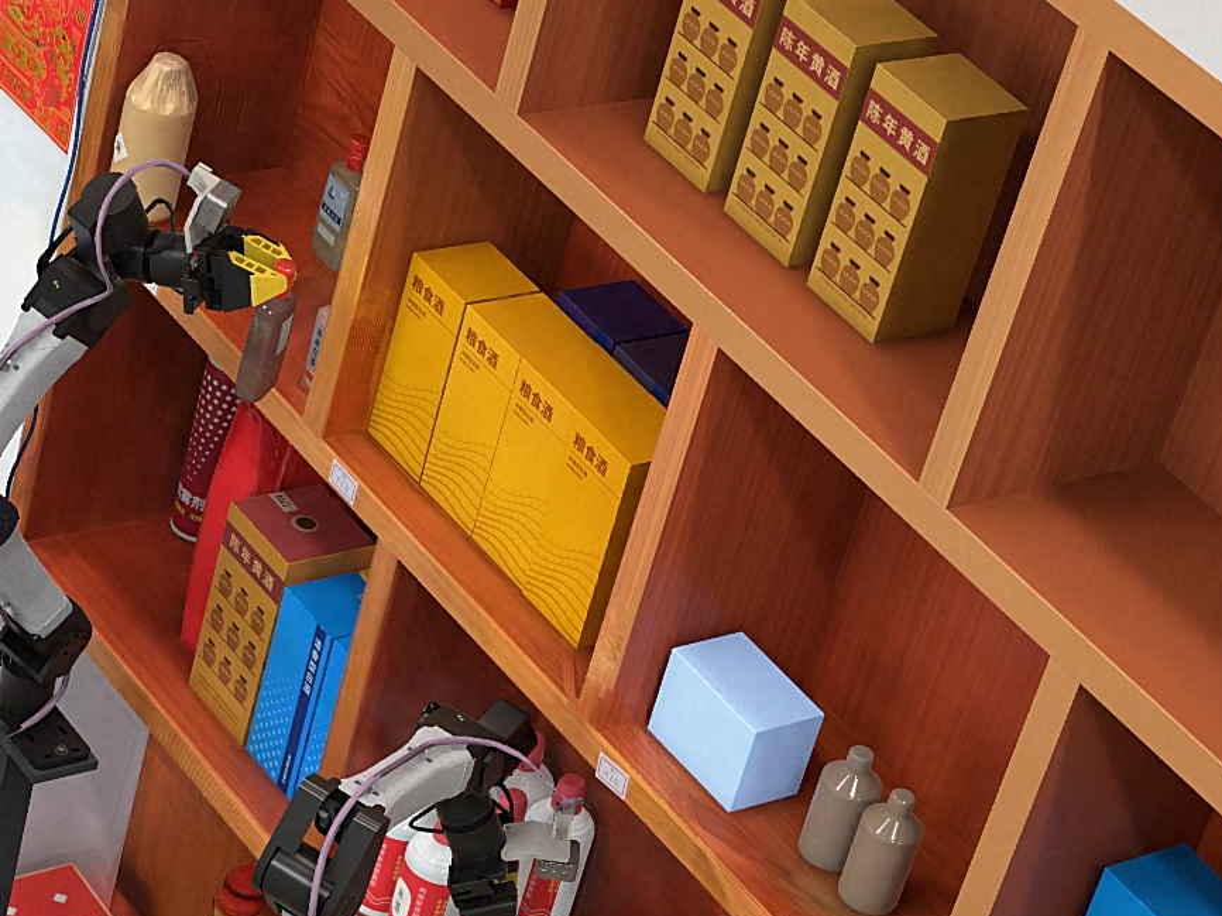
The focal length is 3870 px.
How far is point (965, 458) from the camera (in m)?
3.274
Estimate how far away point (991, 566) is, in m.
3.269
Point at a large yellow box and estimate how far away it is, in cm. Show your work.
Location: (546, 415)
Edge pixels: (477, 543), (603, 348)
Apparent size = √((603 - 477)² + (543 - 348)²) = 232 px
Physical size ≈ 24.3 cm
Distance = focal length × physical size / apparent size = 3870 × 24.3 / 232 = 405.3 cm
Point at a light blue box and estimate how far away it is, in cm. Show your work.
Location: (764, 747)
Edge pixels: (670, 657), (800, 786)
Apparent size = √((800 - 670)² + (786 - 657)²) = 183 px
Physical size ≈ 17.8 cm
Distance = focal length × physical size / apparent size = 3870 × 17.8 / 183 = 376.4 cm
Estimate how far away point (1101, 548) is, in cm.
331.7
